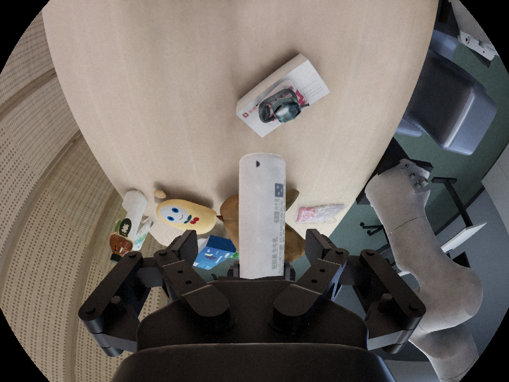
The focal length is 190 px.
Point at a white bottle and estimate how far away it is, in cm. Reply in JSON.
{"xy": [261, 225], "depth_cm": 18.0}
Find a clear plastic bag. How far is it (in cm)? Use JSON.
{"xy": [311, 207], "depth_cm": 50.8}
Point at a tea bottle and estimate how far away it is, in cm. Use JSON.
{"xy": [123, 227], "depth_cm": 38.7}
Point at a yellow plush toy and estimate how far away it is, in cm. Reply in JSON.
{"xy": [192, 218], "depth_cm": 44.8}
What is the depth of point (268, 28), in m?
0.199
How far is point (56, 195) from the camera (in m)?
0.677
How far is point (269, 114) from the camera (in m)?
0.240
